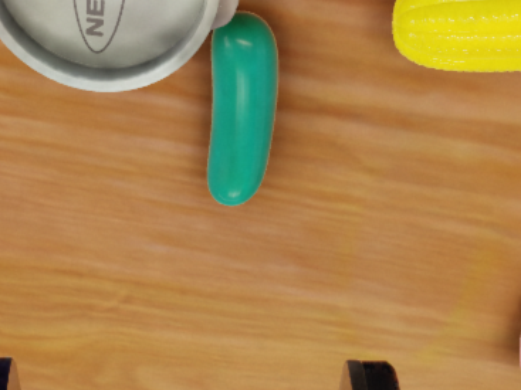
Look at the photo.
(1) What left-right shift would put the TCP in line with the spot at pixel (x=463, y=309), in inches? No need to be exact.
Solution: right by 5
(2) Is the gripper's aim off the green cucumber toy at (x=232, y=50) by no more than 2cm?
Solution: nope
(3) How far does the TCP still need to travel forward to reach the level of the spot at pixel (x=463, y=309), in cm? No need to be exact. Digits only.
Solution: 18
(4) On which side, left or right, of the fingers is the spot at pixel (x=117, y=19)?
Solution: left
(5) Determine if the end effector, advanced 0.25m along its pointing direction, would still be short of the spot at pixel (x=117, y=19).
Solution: nope
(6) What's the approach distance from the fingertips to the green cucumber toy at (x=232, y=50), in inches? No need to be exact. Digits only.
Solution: 7
